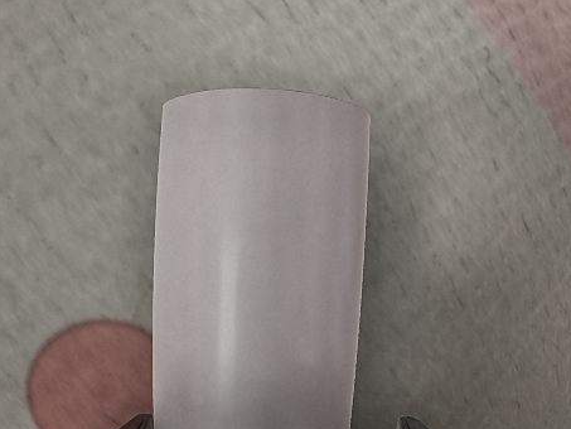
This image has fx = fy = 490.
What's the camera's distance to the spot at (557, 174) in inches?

5.6

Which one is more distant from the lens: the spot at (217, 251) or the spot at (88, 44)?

spot at (88, 44)

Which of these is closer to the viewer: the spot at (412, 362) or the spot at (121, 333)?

spot at (121, 333)

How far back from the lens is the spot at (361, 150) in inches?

3.1

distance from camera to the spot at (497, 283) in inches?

5.3

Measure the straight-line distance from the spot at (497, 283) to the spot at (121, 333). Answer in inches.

4.1

